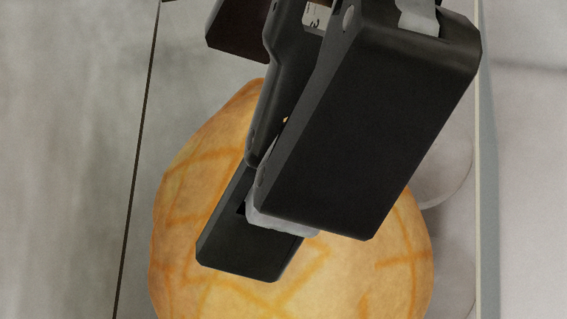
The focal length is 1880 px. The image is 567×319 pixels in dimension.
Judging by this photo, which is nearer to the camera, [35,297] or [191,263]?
[191,263]

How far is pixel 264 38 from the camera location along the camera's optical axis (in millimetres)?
417

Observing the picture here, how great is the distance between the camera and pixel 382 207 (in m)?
0.399

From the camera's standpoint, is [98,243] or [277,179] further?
[98,243]

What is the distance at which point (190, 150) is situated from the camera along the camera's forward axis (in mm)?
534

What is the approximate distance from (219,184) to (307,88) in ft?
0.429

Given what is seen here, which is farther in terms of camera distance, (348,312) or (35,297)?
(35,297)

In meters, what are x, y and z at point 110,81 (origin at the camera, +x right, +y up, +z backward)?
(-0.060, 0.027, -0.655)

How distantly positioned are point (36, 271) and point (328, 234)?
0.104 metres

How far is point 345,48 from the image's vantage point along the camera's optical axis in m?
0.370

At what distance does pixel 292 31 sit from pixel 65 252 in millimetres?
198

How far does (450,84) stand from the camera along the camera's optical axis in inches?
14.76

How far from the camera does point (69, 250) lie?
23.32 inches

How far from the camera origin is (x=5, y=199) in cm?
54.4

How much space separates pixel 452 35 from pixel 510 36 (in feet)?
0.871

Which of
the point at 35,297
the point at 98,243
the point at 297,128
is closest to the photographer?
the point at 297,128

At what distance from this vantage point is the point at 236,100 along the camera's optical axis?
1.762 feet

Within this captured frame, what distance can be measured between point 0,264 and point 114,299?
0.076m

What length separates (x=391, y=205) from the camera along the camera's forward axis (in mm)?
399

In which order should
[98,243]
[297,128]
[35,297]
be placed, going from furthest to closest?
[98,243] > [35,297] > [297,128]

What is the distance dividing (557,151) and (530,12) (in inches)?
1.85

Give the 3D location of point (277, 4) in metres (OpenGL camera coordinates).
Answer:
(-0.001, 0.034, -0.413)

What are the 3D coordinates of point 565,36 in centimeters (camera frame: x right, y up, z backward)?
(9.4, 4.1, -62.5)
